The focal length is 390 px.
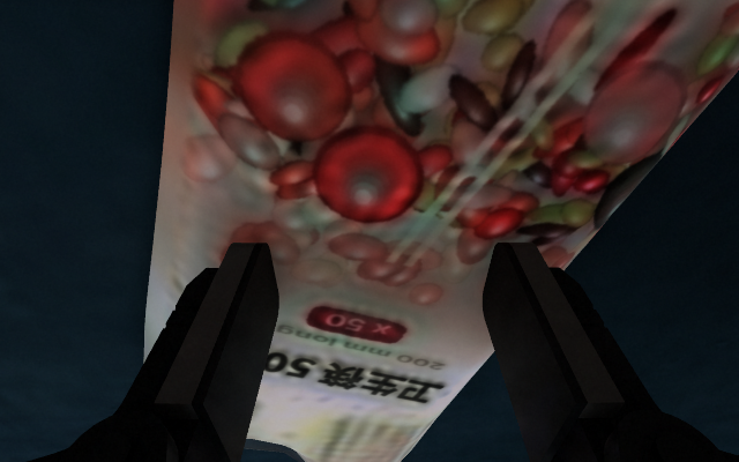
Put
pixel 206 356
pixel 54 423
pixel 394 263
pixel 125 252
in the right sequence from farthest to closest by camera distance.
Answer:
pixel 54 423 → pixel 125 252 → pixel 394 263 → pixel 206 356

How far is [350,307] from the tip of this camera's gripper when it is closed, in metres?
0.017

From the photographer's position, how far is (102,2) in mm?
79

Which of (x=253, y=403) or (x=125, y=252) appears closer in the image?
(x=253, y=403)

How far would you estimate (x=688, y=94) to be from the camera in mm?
67

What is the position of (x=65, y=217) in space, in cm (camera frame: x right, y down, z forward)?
(-8.7, -0.4, 11.1)

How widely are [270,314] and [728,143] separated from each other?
0.122m

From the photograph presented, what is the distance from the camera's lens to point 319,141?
7.0 cm

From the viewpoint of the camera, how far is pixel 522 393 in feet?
0.227

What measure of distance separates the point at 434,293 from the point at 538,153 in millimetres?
41

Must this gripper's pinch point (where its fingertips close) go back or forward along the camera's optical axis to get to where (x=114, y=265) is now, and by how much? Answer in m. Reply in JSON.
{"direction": "forward", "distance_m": 0.037}

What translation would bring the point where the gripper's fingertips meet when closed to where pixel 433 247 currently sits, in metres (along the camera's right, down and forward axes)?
(0.011, -0.008, 0.001)

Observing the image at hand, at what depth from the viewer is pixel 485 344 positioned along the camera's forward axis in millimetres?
108

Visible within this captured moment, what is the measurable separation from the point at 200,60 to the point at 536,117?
63 mm

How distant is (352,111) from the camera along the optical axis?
0.067 meters

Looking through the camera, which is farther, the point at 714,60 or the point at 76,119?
the point at 76,119

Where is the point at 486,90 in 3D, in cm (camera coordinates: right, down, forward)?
(2.0, -2.4, 6.5)

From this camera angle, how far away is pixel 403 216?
81 millimetres

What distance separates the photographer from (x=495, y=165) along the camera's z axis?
0.074m

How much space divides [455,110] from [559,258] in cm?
4.6

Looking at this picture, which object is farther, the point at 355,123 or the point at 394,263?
the point at 394,263

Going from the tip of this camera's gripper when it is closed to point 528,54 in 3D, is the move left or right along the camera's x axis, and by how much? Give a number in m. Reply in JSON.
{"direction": "right", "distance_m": 0.023}

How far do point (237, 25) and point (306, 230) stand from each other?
0.039m

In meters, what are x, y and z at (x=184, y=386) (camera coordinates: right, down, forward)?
(-0.026, 0.021, 0.053)

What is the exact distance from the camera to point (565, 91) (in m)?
0.066

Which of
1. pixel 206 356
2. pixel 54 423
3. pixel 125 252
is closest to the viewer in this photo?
pixel 206 356
